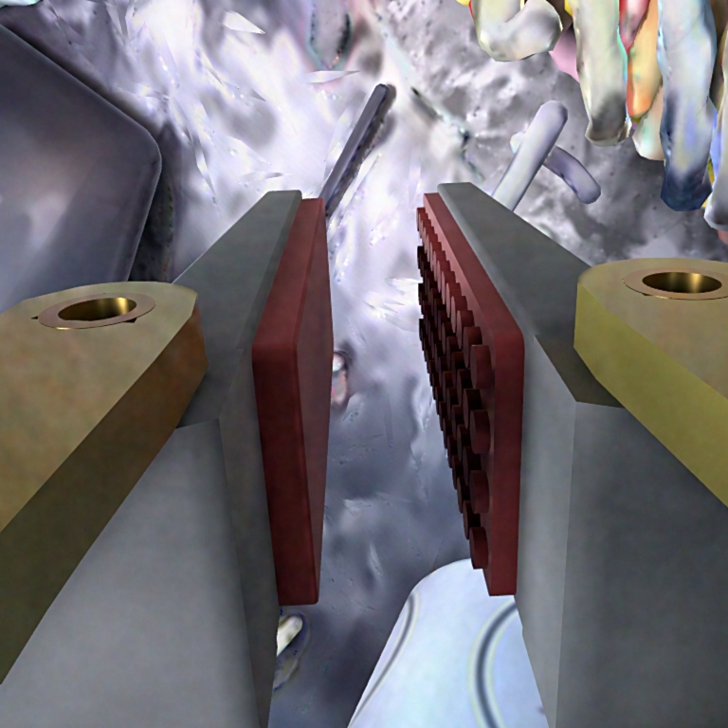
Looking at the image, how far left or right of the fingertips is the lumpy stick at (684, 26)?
Right by 52 millimetres.

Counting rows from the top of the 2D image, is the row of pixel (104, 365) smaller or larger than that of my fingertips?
Larger.

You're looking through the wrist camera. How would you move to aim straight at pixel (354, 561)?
Left by 4 millimetres / down by 145 millimetres.

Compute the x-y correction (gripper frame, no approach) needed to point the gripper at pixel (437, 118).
Right by 19 millimetres / up by 12 millimetres.

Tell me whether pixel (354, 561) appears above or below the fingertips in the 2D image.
Below.

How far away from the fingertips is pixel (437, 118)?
Roughly 109 millimetres.

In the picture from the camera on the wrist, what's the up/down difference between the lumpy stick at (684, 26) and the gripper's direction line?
Up by 32 millimetres.

